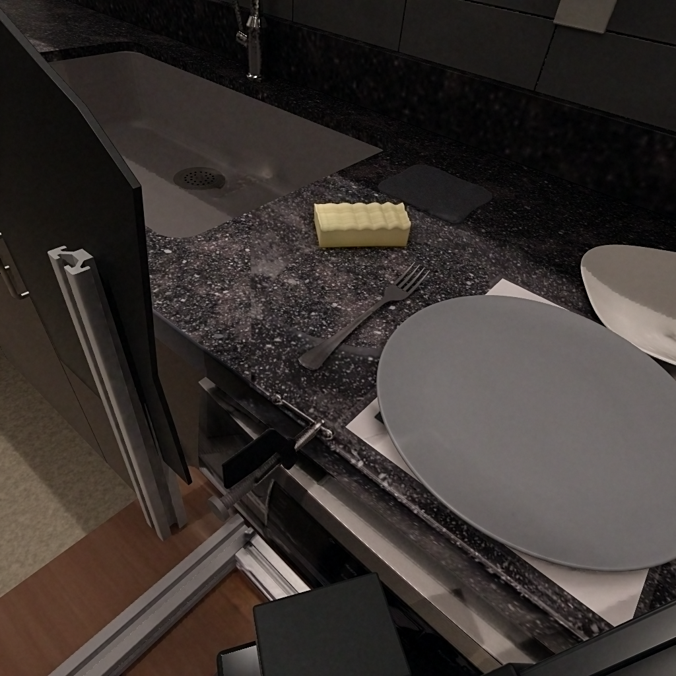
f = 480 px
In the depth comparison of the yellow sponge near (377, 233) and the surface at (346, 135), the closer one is the yellow sponge near (377, 233).
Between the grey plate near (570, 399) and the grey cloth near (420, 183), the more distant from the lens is the grey cloth.
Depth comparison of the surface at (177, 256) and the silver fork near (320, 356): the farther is the surface at (177, 256).
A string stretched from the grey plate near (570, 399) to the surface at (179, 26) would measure 1196 millimetres.
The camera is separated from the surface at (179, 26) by 1112 millimetres.
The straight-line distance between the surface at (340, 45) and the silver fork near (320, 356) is 715 millimetres.
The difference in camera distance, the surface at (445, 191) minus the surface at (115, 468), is -486 millimetres.
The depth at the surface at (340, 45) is 874 millimetres.
